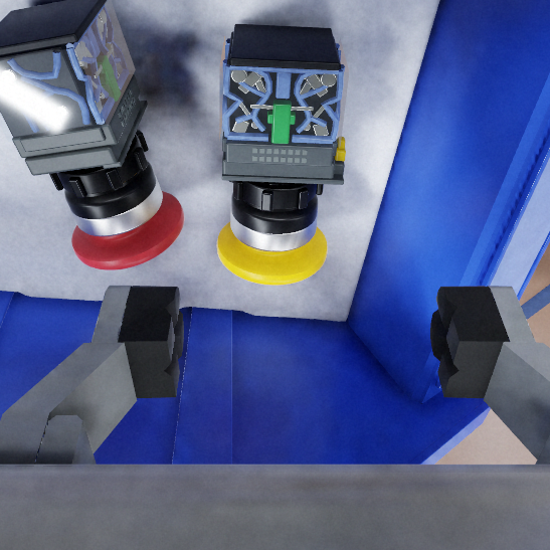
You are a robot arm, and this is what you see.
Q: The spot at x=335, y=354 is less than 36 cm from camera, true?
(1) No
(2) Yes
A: (2)
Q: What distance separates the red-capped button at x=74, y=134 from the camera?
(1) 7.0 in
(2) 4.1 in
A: (1)
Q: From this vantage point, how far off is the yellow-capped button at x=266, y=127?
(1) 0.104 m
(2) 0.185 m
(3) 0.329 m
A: (2)
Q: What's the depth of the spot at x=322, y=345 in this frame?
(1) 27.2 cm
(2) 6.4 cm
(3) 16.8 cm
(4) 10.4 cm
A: (1)
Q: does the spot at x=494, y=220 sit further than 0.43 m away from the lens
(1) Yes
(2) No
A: (2)
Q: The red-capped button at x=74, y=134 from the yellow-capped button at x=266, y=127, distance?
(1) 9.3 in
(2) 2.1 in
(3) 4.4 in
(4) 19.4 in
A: (2)
